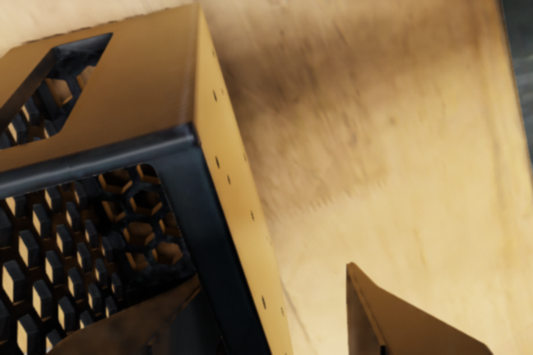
I'd like the distance from the camera to the surface at (x=445, y=83). Give it in mm. Answer in a sentence.

The surface at (x=445, y=83) lies at roughly 271 mm from the camera.

how much to move the arm left or right and up or down so it lines up with the surface at (x=445, y=83)
Give it in mm. Answer in a sentence.

Centering the claw on the surface at (x=445, y=83) means moving it 71 mm to the right and 69 mm up.

Tell me the sideways distance I'd have to cover to line up with the surface at (x=500, y=256). Give it in mm. Answer in a sentence.

Relative to the jaws, the side-to-side position of the surface at (x=500, y=256) is 114 mm to the right.

